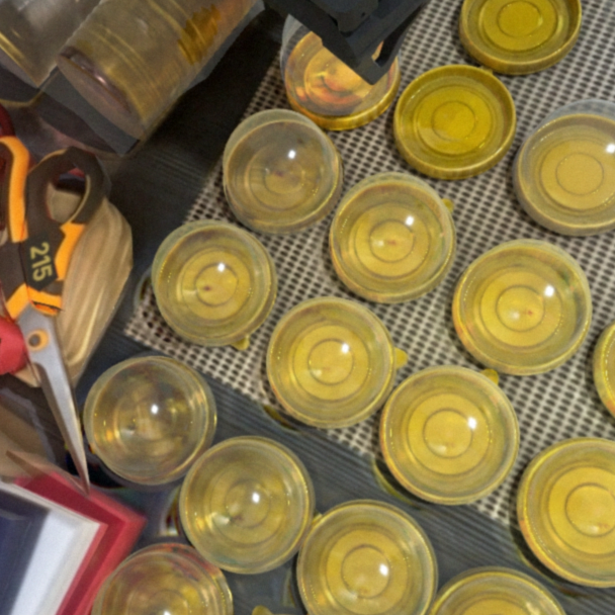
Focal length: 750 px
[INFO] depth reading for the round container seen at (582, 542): 32.1 centimeters
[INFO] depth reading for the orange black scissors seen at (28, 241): 40.8 centimeters
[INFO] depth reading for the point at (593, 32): 43.2 centimeters
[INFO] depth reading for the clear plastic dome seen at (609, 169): 36.2 centimeters
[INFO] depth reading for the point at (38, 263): 40.4 centimeters
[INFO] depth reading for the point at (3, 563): 31.8 centimeters
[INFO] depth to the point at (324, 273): 41.7 centimeters
